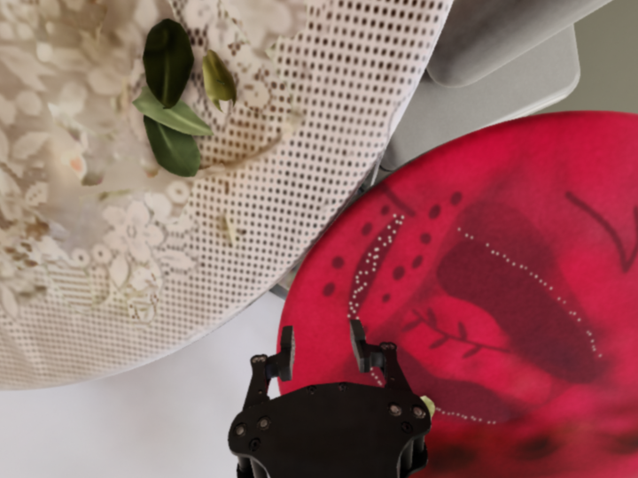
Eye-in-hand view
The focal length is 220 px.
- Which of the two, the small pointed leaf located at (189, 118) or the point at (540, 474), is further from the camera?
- The point at (540, 474)
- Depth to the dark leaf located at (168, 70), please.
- 17.2 cm
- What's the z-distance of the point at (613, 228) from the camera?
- 19.9 cm
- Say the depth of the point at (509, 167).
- 18.9 cm
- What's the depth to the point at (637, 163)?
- 18.4 cm
